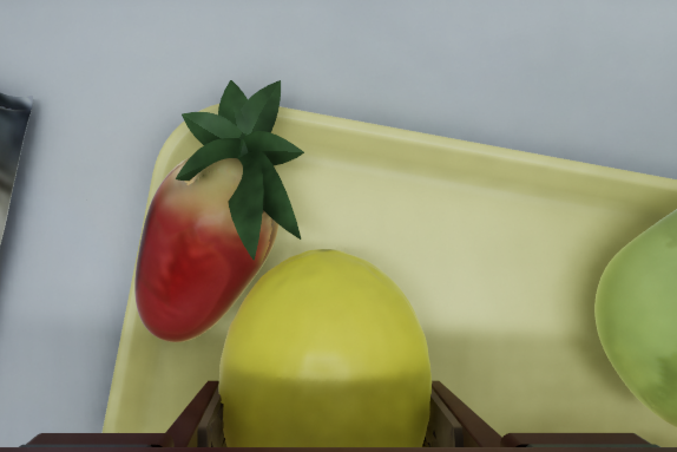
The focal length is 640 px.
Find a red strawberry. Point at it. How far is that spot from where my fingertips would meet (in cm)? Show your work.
Where the fingertips would meet: at (323, 422), depth ≈ 18.3 cm
Red strawberry: at (195, 248), depth ≈ 19.1 cm
Ahead = object depth - fingertip depth = 19.1 - 18.3 = 0.8 cm
Right of the fingertips ≈ -3.8 cm
Down from the fingertips ≈ -5.0 cm
Total distance = √(ahead² + right² + down²) = √(0.8² + (-3.8)² + (-5.0)²) = 6.3 cm
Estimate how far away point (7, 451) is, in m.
0.100
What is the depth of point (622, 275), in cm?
19.0
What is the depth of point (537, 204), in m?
0.233
